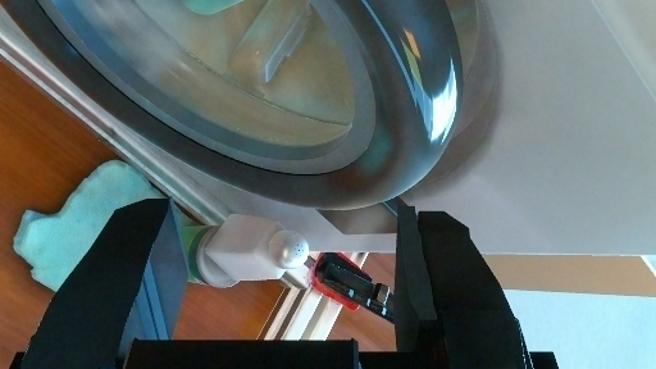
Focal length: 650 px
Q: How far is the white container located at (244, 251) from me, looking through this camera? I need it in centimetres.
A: 42 cm
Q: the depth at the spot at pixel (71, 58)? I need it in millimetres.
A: 356 mm
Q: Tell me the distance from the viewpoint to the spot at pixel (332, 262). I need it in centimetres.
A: 55 cm
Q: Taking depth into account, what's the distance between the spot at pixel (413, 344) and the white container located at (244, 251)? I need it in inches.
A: 12 in
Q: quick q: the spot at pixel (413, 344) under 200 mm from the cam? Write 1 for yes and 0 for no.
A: 1
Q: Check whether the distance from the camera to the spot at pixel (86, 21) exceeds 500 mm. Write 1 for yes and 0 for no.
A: 0
